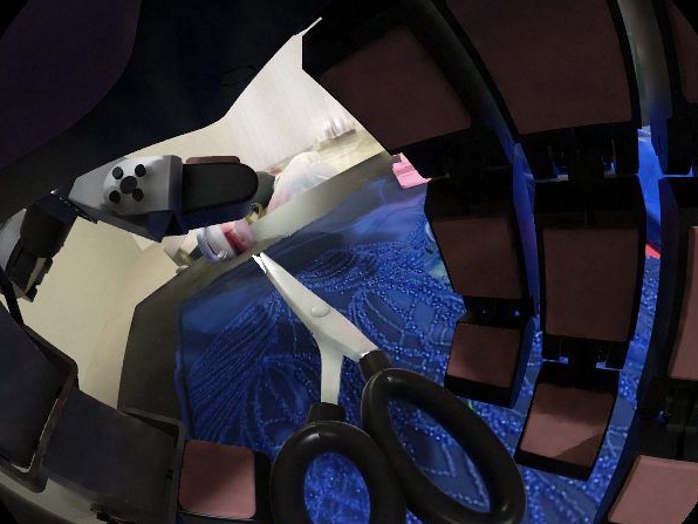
Question: Estimate the camera's range to the scissors @ column 504, row 477. Use inches.
Answer: 2.1

Question: Which is nearer to the camera, would you say: the surface at column 235, row 387 or the surface at column 351, row 279?
Answer: surface at column 235, row 387

Question: How far back from the lens is the surface at column 479, row 171 (inches)?
Answer: 2.8

